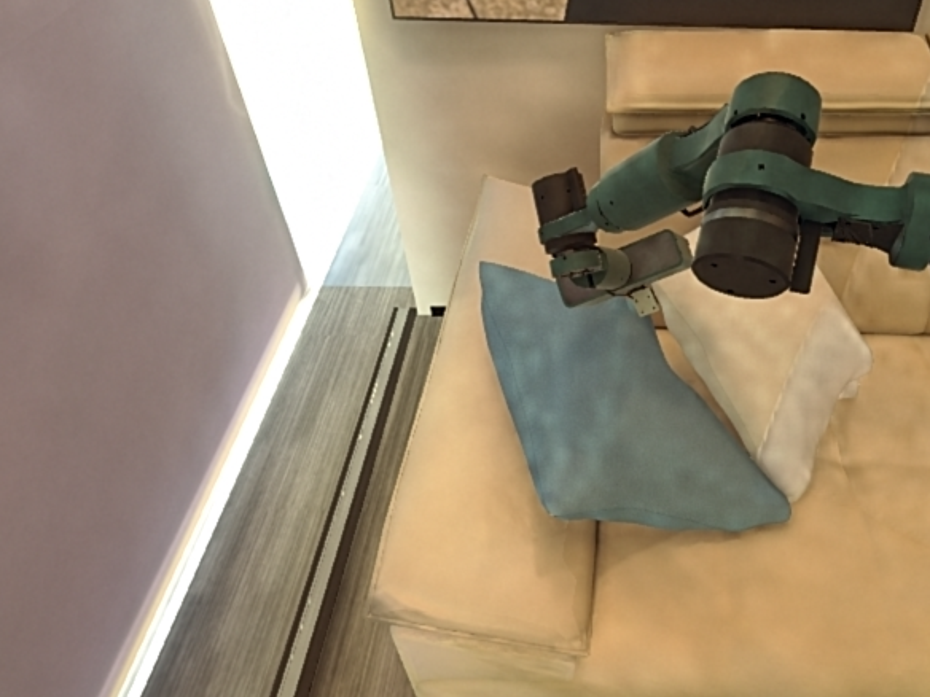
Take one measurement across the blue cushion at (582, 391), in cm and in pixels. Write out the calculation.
Physical size ≈ 47.8 cm
Edge pixels: (484, 261), (685, 529)
Size in the image = √((685 - 484)² + (529 - 261)²) = 335 px
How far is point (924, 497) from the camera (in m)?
1.090
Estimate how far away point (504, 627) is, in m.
0.917
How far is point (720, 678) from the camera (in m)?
0.958
